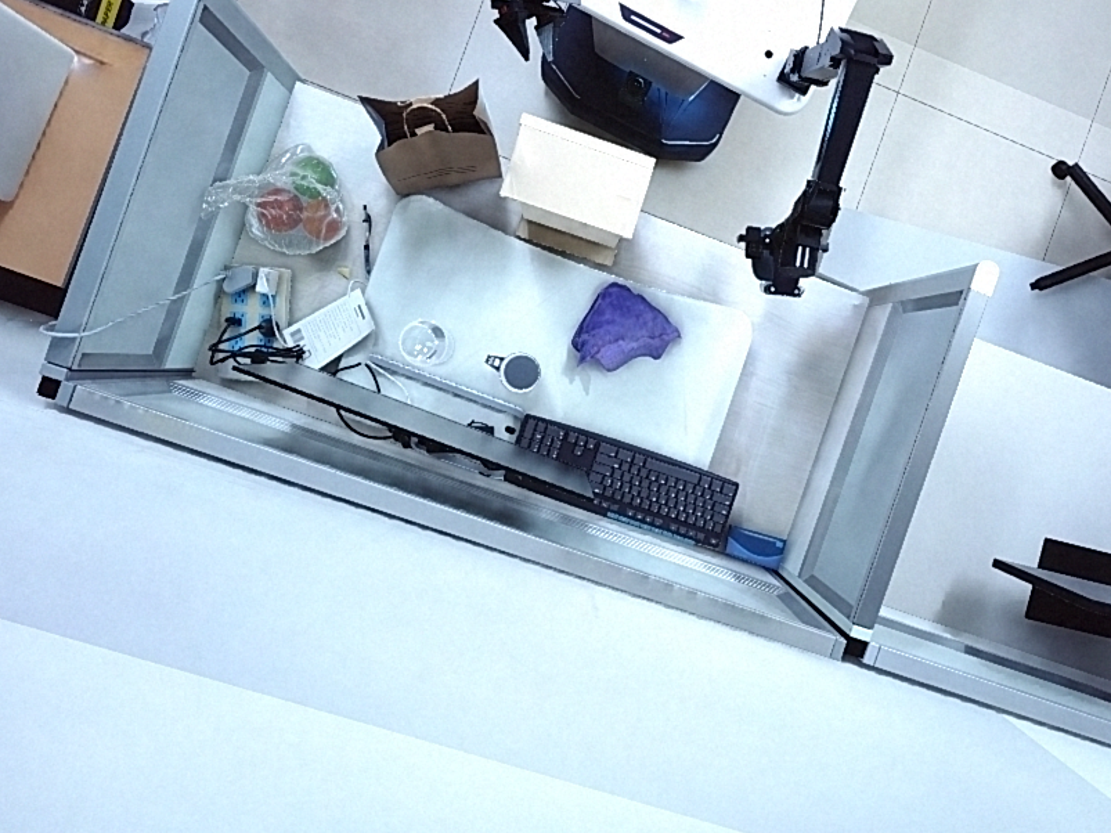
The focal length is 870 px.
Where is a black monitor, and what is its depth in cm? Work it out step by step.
Pixel: (372, 410)
Edges: (242, 365), (592, 491)
Span in the image = √((592 - 242)² + (491 - 365)²) = 372 px
Actual span ≈ 54.3 cm
Distance = focal length · actual span / span in the image = 870 · 54.3 / 372 = 127.0 cm
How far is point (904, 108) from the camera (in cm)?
257.6
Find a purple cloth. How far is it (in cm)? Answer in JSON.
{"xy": [623, 334], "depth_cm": 165.0}
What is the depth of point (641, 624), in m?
1.173
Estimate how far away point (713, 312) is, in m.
1.705
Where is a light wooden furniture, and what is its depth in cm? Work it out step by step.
Pixel: (592, 201)
Edges: (508, 170), (638, 213)
Span in the image = √((638 - 508)² + (213 - 170)²) = 137 px
Actual span ≈ 19.6 cm
Distance = focal length · actual span / span in the image = 870 · 19.6 / 137 = 124.5 cm
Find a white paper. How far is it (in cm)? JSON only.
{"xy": [349, 330], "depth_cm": 161.2}
